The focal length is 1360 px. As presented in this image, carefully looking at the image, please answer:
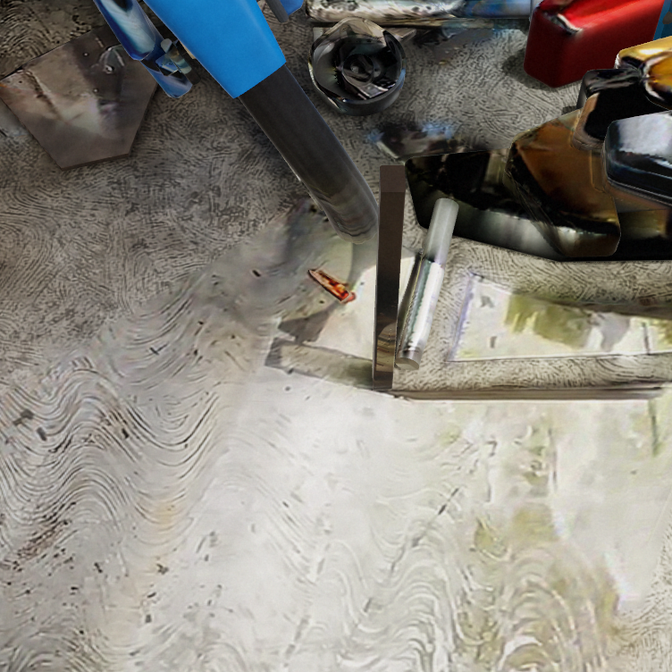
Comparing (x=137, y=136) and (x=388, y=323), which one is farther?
(x=137, y=136)

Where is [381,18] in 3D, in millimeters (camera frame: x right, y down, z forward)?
(56, -391, 1669)

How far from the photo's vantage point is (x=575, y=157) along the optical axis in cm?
152.8

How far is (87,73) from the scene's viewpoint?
64.73 inches

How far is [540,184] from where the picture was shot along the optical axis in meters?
1.512

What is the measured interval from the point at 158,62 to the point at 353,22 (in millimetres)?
345

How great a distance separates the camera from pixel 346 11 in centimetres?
166.0

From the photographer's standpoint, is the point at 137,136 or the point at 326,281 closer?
the point at 326,281

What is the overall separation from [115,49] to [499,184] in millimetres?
498

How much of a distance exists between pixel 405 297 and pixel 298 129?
15.02 inches

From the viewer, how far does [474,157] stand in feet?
5.174

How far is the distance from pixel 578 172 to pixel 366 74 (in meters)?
0.285

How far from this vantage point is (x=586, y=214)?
4.895 ft

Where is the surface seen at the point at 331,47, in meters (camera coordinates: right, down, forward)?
(-0.005, -0.349, 1.645)

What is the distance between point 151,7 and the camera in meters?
1.063

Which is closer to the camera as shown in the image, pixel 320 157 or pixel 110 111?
pixel 320 157

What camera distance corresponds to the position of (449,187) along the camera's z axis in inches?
61.34
